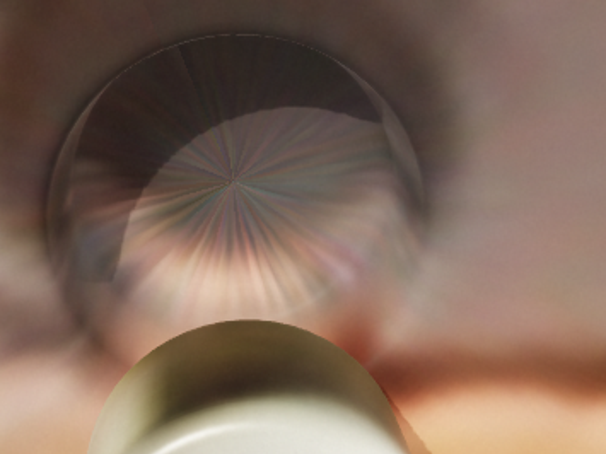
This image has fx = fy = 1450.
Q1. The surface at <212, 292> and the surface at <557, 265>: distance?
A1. The straight-line distance between the surface at <212, 292> and the surface at <557, 265> is 3.6 centimeters.

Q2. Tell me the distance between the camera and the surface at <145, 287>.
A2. The depth of the surface at <145, 287> is 14.7 centimeters.

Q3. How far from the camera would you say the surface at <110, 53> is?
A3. The surface at <110, 53> lies at roughly 12.4 centimeters from the camera.

